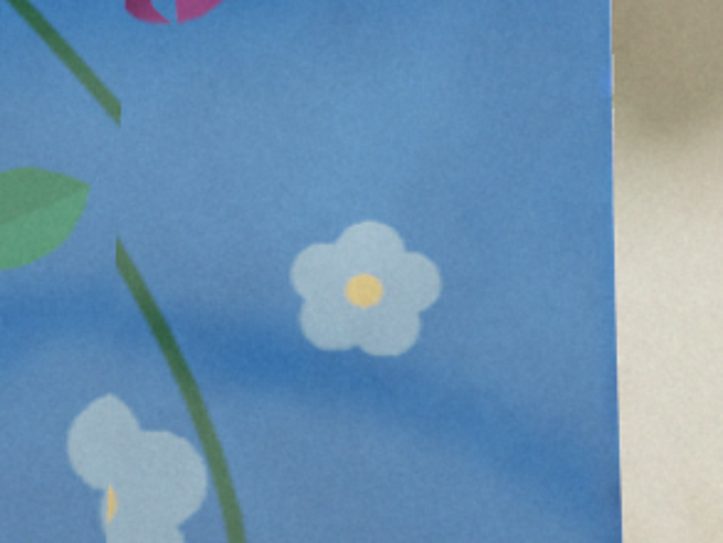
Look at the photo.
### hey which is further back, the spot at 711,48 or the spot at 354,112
spot at 711,48

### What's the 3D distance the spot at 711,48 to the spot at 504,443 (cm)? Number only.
21.8

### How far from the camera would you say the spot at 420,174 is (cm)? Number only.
10.1

